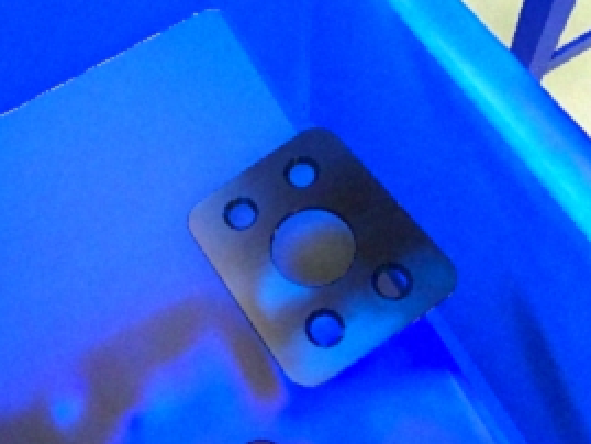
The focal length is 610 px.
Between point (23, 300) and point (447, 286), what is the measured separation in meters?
0.107

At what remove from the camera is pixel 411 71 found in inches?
7.65

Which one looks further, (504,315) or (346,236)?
(504,315)

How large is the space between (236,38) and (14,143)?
75 millimetres

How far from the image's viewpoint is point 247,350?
145mm

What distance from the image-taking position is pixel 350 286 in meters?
0.144

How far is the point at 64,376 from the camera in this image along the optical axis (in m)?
0.146

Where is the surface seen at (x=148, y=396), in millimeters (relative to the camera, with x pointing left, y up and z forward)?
(35, -42, 143)

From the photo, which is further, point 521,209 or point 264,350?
point 521,209

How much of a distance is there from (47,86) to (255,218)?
97 mm

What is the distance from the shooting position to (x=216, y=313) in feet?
0.489

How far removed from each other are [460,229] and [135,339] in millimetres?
113

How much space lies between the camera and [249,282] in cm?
14.7

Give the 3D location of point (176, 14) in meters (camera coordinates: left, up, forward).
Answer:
(0.040, 0.071, 0.199)

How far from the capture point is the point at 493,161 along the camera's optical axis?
17.8 centimetres

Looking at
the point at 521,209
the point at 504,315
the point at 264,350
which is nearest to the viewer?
the point at 264,350

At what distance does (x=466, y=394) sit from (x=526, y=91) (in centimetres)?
8.4

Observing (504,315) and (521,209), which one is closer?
(521,209)

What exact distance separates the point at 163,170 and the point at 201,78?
31 millimetres

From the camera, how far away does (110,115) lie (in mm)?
174

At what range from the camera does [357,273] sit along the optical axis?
14.5 cm

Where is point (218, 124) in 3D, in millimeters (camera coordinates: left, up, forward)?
(22, 28, 169)

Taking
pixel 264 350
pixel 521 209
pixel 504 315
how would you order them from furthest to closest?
pixel 504 315 > pixel 521 209 > pixel 264 350
